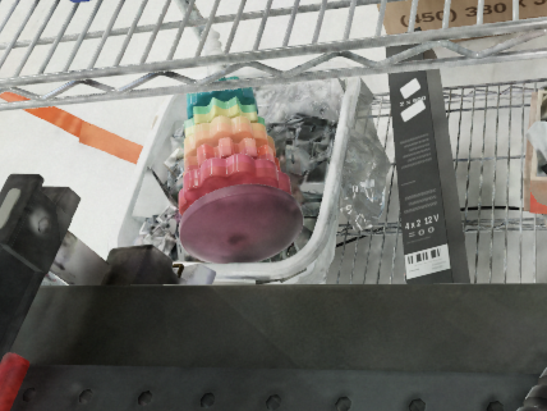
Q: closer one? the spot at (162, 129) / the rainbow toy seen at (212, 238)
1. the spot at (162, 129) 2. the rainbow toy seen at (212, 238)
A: 2
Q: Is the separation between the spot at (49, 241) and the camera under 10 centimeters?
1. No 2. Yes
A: 1
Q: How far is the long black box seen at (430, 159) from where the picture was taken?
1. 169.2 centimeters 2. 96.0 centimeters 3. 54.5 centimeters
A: 2
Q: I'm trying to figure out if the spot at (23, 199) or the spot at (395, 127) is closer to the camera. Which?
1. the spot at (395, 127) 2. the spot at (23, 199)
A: 2
